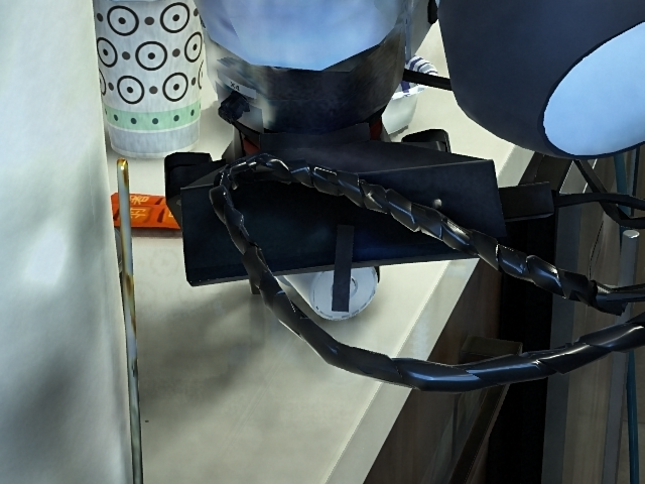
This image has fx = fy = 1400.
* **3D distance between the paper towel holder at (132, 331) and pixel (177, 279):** 37 cm
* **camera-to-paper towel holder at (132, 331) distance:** 41 cm
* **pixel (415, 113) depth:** 102 cm
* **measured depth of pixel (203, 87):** 108 cm
